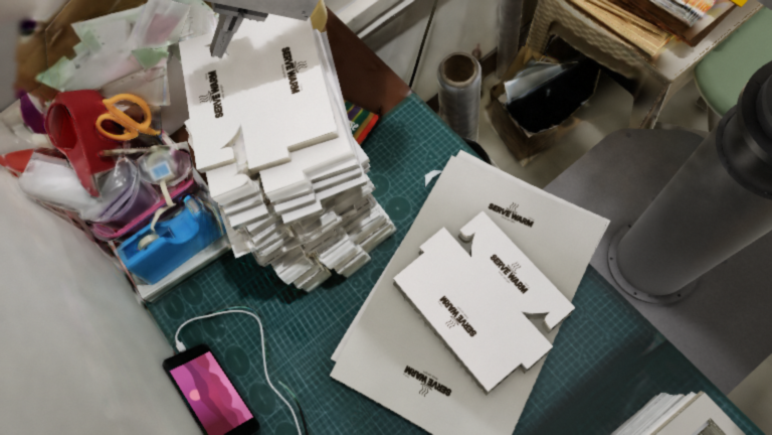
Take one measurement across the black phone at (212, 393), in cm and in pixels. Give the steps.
Real size: about 7.7 cm
Edge pixels: (188, 409), (232, 382)
Apparent size = sqrt((232 - 188)^2 + (409 - 382)^2) = 52 px
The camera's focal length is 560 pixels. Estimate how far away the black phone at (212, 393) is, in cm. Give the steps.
Distance from the camera = focal length * real size / apparent size = 560 * 7.7 / 52 = 82.9 cm
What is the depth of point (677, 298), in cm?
119.8
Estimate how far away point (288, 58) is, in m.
0.71
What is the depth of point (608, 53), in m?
1.36
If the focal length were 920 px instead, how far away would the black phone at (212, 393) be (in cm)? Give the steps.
Distance from the camera = focal length * real size / apparent size = 920 * 7.7 / 52 = 136.2 cm
